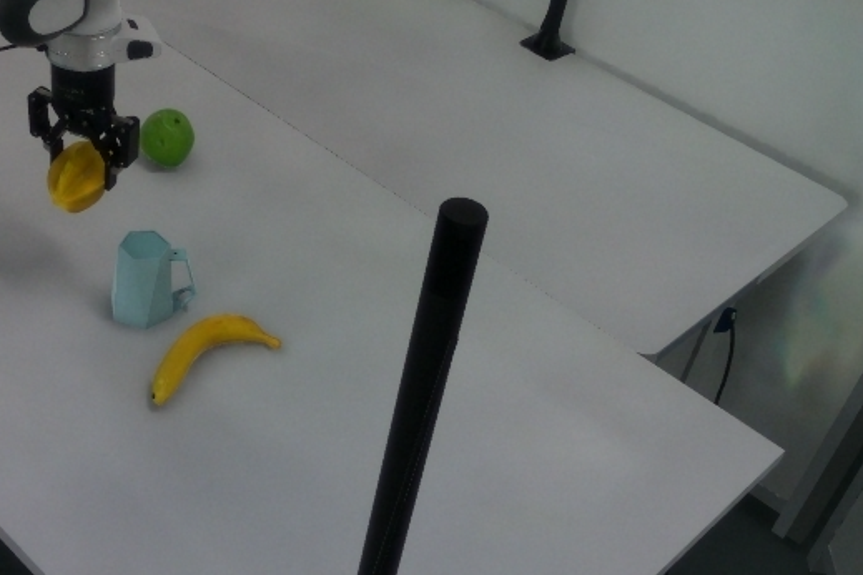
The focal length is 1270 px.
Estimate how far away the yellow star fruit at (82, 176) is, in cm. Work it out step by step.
Real span ≈ 6.9 cm
Opposite edges: (48, 176), (104, 176)
Span in pixels = 104 - 48 = 56 px
Distance from the camera = focal length × real span / span in pixels = 1270 × 6.9 / 56 = 156.5 cm
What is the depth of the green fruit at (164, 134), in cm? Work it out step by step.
Real span ≈ 8.2 cm
Opposite edges: (147, 117), (187, 157)
Span in pixels = √((187 - 147)² + (157 - 117)²) = 57 px
Distance from the camera = focal length × real span / span in pixels = 1270 × 8.2 / 57 = 182.7 cm
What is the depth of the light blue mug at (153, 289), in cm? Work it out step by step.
Real span ≈ 12.1 cm
Opposite edges: (153, 230), (153, 325)
Span in pixels = 325 - 230 = 95 px
Distance from the camera = focal length × real span / span in pixels = 1270 × 12.1 / 95 = 161.8 cm
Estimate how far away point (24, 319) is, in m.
1.600
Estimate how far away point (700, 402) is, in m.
1.604
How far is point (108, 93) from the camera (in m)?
1.485
